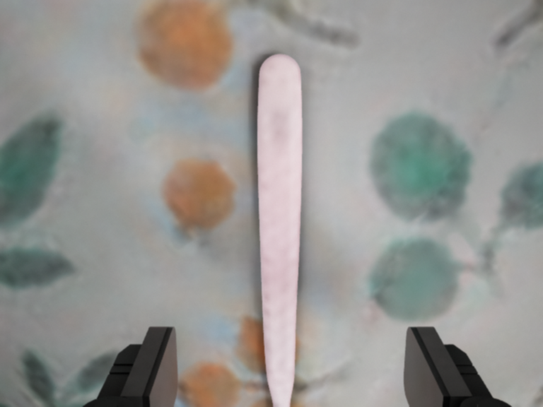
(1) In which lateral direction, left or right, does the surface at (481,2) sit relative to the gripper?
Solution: right
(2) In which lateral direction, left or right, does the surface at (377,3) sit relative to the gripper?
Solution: right
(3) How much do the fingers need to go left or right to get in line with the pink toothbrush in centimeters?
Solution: 0.5 left
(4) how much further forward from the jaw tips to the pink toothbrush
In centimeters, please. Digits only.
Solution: 2.8
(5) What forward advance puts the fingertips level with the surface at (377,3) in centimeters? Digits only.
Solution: 3.6
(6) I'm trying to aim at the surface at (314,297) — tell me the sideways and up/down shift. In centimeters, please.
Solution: 0.9 right and 0.2 up
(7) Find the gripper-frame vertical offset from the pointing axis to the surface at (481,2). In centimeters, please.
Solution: 9.8 up
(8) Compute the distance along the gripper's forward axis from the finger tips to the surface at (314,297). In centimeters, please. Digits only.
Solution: 3.6
